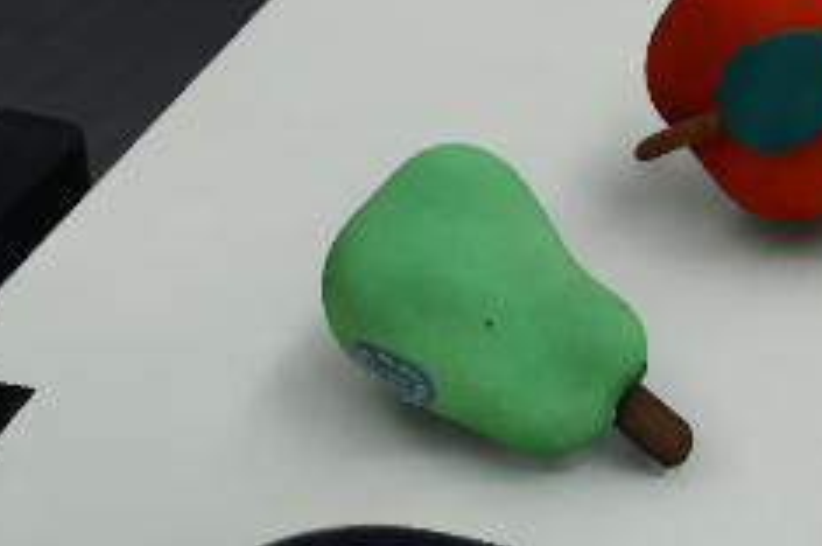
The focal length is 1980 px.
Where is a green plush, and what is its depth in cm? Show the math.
Pixel: (491, 320)
Edges: (374, 194), (583, 444)
Apparent span = √((583 - 374)² + (444 - 194)²) = 326 px
Physical span ≈ 7.8 cm
Distance from the camera = focal length · physical span / apparent span = 1980 · 7.8 / 326 = 47.4 cm
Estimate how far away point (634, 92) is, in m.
0.623
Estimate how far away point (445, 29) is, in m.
0.669
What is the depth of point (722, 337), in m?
0.509
